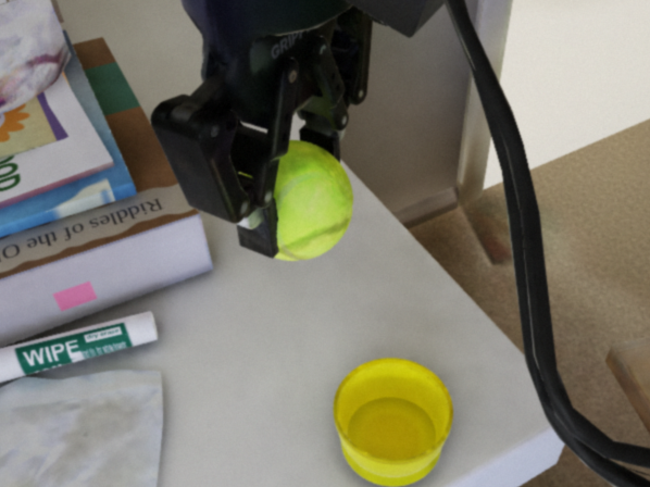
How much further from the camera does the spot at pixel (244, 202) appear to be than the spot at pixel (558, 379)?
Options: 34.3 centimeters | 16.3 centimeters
16.3 centimeters
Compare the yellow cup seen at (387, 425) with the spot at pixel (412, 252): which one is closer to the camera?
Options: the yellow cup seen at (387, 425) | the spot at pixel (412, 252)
the yellow cup seen at (387, 425)
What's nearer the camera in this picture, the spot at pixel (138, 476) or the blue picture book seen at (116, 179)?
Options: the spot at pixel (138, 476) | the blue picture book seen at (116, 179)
the spot at pixel (138, 476)
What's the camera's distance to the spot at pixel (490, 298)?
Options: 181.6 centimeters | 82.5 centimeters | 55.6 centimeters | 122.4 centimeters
181.6 centimeters
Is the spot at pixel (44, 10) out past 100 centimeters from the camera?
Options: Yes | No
No
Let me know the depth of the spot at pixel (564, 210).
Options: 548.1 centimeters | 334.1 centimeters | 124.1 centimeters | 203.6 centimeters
203.6 centimeters
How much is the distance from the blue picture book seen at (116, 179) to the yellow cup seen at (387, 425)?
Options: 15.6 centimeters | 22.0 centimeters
22.0 centimeters
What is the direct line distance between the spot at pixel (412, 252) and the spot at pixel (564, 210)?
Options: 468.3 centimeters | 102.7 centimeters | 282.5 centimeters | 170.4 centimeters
170.4 centimeters
